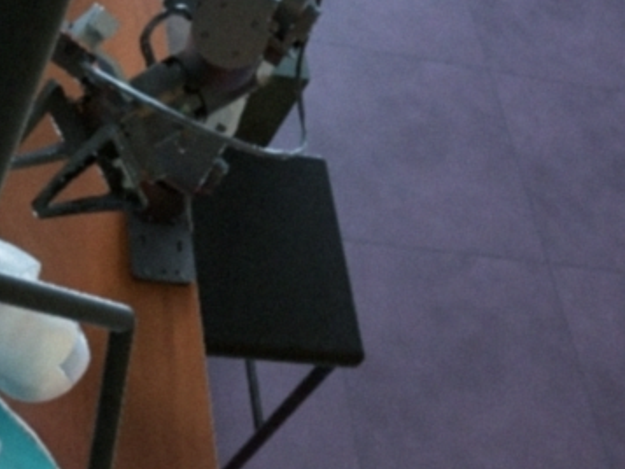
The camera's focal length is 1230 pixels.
From the lens, the point at x=114, y=422 is about 0.81 meters away.
From the look of it, the point at x=438, y=429 is 2.60 meters from the camera.
In camera coordinates, the point at x=494, y=403 has a depth of 2.70 meters.
In this image, the point at x=282, y=258 is behind the point at x=193, y=133 by roughly 0.95 meters.
From where the picture was taken, the point at x=21, y=200 is about 1.25 meters away.
